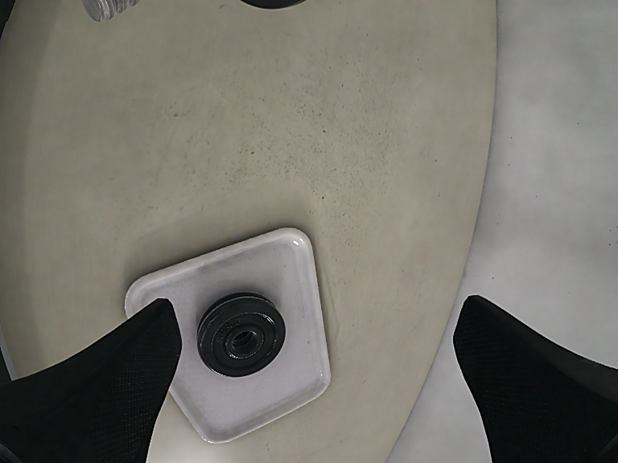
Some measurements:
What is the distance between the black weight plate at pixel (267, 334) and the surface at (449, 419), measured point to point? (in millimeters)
Around 526 millimeters.

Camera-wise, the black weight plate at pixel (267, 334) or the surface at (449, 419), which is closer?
The black weight plate at pixel (267, 334).

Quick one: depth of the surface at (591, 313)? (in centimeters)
Around 32.2 centimeters.

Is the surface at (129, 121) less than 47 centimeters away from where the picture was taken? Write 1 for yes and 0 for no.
1

